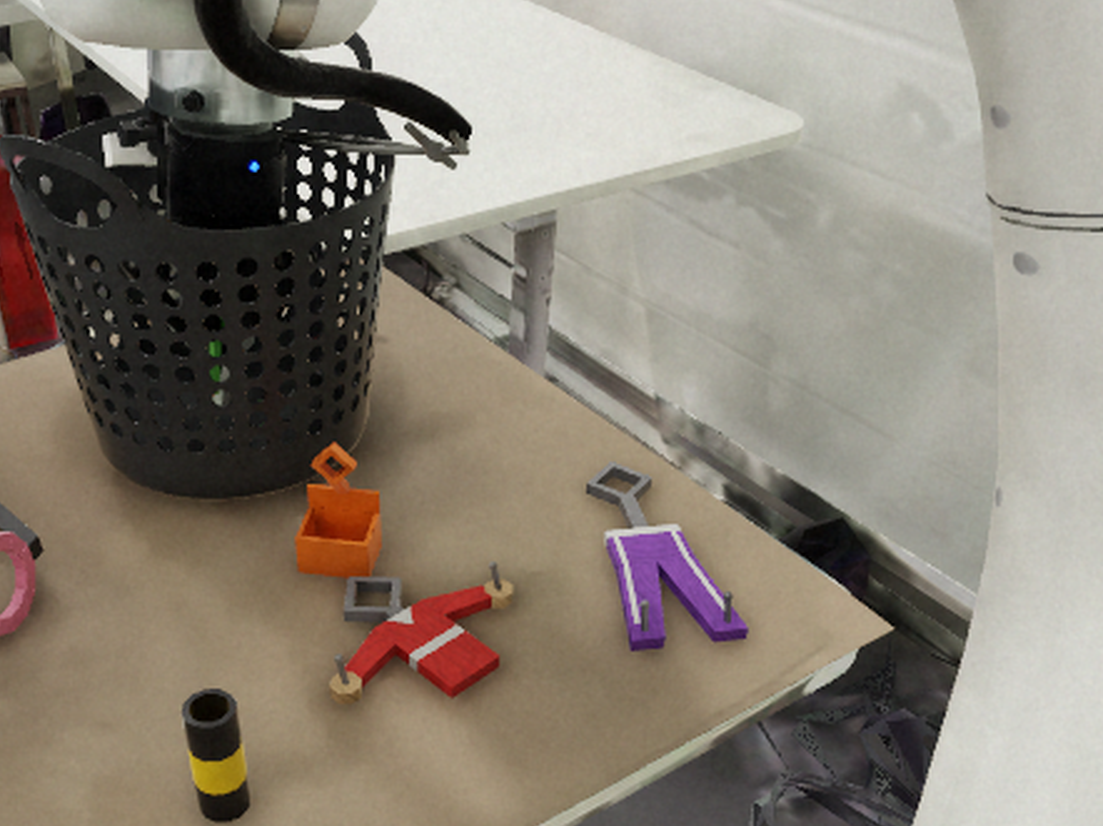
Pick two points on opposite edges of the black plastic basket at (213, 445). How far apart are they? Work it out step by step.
Physical size ≈ 21.3 cm
Edge pixels: (45, 290), (376, 326)
Apparent size = sqrt((376 - 45)^2 + (326 - 290)^2) = 333 px
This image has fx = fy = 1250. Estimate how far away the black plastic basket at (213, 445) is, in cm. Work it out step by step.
Depth = focal length * physical size / apparent size = 1250 * 21.3 / 333 = 80.0 cm
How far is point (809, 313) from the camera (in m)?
2.123
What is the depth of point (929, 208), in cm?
185.5
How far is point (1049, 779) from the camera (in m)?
0.310
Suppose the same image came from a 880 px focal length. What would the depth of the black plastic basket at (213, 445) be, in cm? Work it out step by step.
Depth = focal length * physical size / apparent size = 880 * 21.3 / 333 = 56.3 cm
